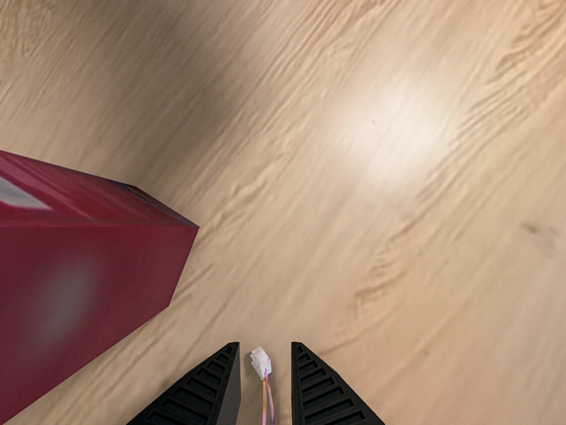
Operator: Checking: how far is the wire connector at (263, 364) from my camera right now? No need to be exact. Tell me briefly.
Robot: It's about 5 inches away.
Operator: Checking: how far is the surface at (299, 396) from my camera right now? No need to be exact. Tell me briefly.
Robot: It's about 3 inches away.
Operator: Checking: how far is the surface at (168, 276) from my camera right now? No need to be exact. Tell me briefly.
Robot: It's about 5 inches away.
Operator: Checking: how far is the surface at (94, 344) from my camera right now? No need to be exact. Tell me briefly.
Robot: It's about 3 inches away.
